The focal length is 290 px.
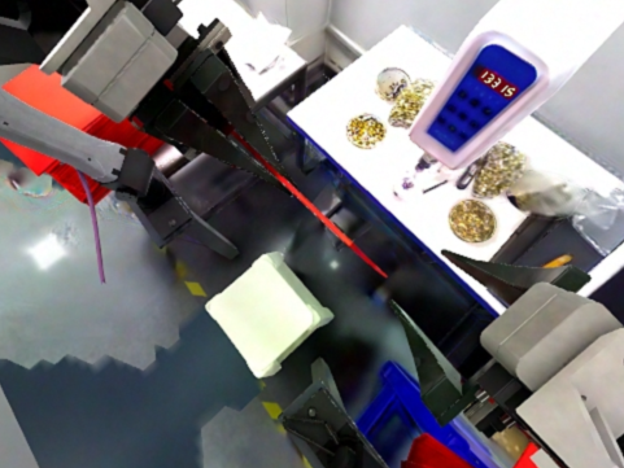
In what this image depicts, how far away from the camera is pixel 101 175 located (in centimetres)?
44.4

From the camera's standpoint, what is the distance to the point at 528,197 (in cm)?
61.1

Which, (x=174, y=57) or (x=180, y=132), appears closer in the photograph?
(x=174, y=57)

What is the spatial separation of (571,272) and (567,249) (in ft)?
1.80

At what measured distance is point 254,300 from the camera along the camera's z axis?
0.88 m

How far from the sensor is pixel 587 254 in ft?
1.98

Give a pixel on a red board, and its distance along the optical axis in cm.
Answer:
[257, 156], 24.3 cm

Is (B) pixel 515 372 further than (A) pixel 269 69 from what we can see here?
No

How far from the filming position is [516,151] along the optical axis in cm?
64.9

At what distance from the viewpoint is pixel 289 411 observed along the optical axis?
536 mm

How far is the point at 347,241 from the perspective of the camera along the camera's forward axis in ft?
0.68

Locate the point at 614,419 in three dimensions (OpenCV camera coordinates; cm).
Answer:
(10.9, 6.7, 12.3)

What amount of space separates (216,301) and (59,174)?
0.51 m

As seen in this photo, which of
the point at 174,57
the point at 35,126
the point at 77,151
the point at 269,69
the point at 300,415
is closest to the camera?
the point at 174,57

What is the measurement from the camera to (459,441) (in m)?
0.81

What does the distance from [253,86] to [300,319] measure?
0.68 m

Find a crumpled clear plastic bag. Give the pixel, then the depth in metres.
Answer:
[605, 221], 0.599 metres

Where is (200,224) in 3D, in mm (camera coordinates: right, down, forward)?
(-340, -32, 838)

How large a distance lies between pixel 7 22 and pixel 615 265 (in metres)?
0.89
